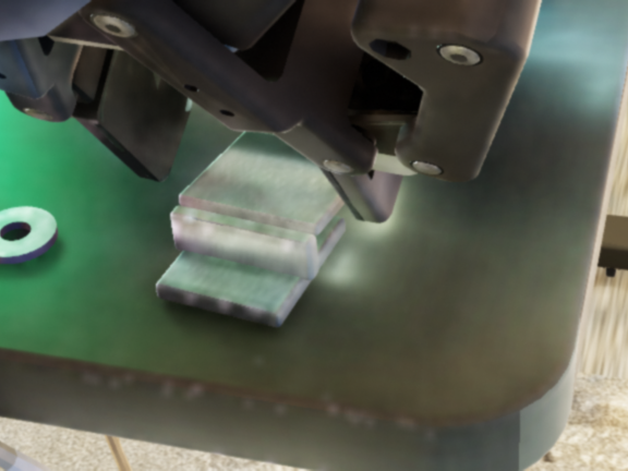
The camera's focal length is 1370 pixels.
The stepped metal block at x=270, y=198 lies at a distance from the spot at x=548, y=447 of about 7.4 cm.
Measured point to point, the spot at x=443, y=294 and the spot at x=109, y=87 are 7.8 cm apart.
The camera sees the stepped metal block at x=270, y=198 at a depth of 28.1 cm.
